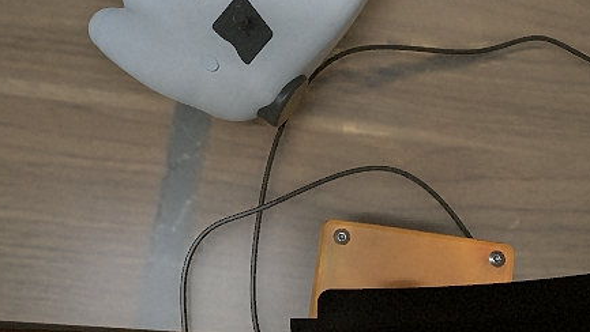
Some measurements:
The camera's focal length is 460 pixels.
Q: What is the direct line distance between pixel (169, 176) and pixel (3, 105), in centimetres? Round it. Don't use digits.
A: Nine centimetres
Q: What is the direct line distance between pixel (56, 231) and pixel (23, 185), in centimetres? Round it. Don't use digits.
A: Three centimetres
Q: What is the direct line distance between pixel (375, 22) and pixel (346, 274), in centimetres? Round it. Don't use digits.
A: Fourteen centimetres
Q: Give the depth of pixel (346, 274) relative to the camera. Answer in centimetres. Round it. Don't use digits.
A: Sixteen centimetres
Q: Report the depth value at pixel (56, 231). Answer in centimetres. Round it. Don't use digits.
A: Twenty-four centimetres
